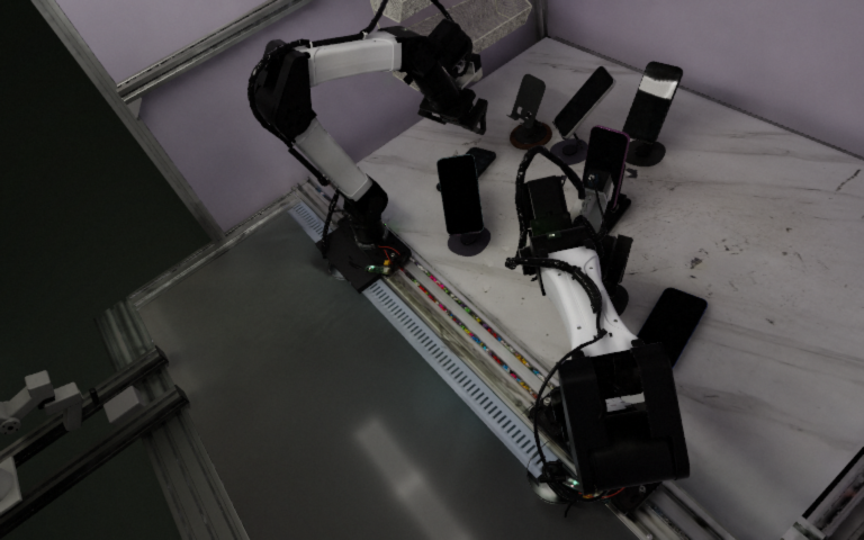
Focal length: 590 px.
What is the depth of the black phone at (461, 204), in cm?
110.4
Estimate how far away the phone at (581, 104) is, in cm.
111.9
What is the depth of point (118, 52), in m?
1.042
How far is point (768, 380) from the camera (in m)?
0.865
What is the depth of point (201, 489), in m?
0.966
